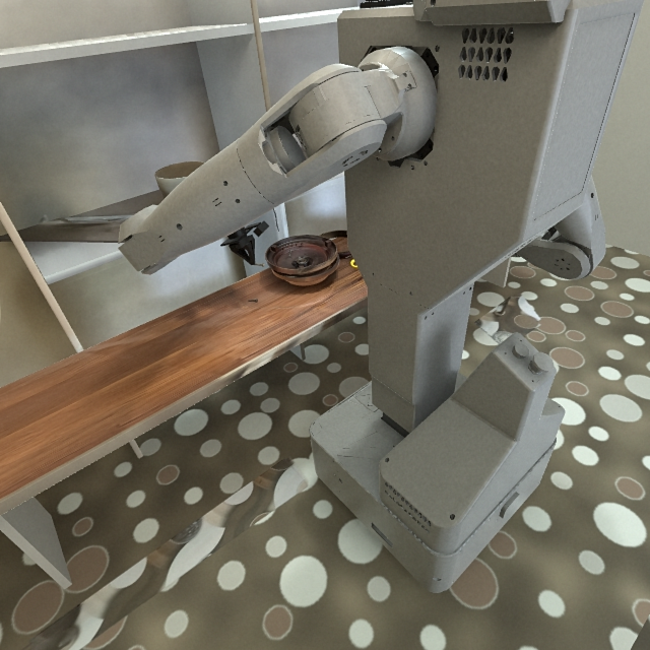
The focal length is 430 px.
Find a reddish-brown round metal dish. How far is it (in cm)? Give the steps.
Pixel: (322, 248)
Edges: (265, 254), (336, 254)
Apparent size = 336 - 265 = 71 px
True size ≈ 24.0 cm
Depth = focal length * true size / apparent size = 430 * 24.0 / 71 = 145.4 cm
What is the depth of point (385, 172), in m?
0.751
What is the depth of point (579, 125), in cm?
57.0
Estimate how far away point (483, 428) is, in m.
0.903
